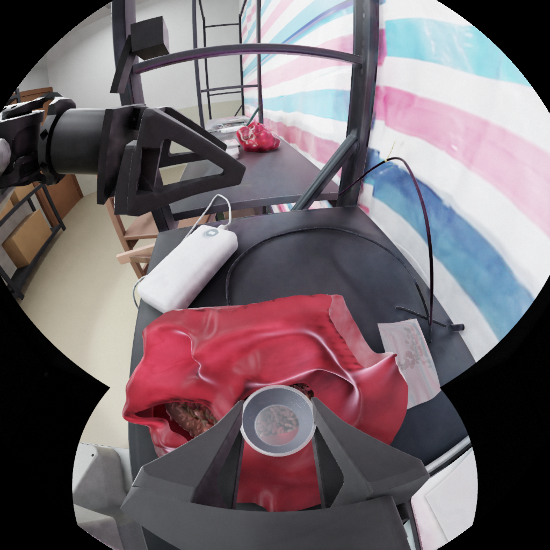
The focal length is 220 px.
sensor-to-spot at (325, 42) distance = 29 cm
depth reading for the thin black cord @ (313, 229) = 35 cm
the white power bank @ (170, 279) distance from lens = 24 cm
